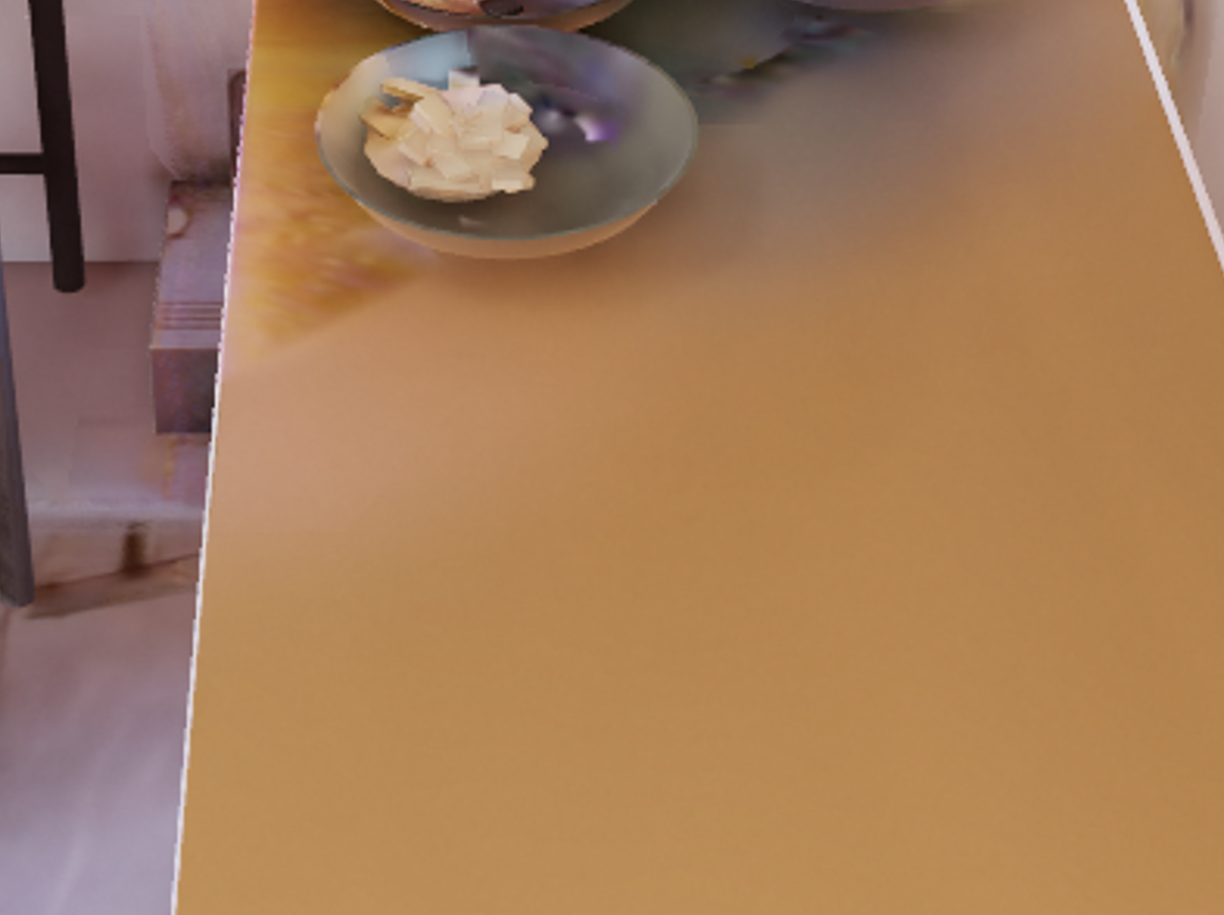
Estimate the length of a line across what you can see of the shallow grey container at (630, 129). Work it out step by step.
True size ~ 25.0 cm
Opposite edges: (314, 141), (697, 141)
Size in pixels = 697 - 314 = 383 px
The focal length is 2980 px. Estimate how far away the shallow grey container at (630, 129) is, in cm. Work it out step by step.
Depth = focal length * true size / size in pixels = 2980 * 25.0 / 383 = 194.5 cm
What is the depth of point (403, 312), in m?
1.88
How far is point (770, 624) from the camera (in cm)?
163.3
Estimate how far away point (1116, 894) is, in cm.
146.7
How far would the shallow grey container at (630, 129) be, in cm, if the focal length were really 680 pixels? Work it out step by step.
Depth = focal length * true size / size in pixels = 680 * 25.0 / 383 = 44.4 cm
